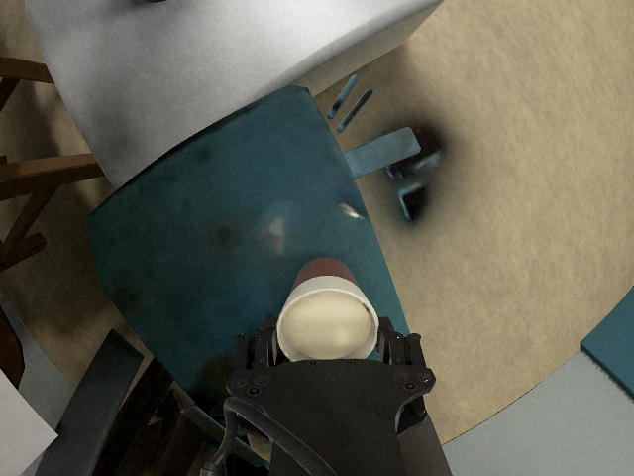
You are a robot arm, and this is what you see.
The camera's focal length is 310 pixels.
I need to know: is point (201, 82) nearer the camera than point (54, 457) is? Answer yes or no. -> No.
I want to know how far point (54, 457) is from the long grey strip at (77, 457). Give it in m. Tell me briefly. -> Roughly 0.024 m.
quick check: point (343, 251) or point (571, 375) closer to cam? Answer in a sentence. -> It's point (343, 251).
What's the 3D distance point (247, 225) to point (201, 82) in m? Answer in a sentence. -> It comes to 0.173 m.
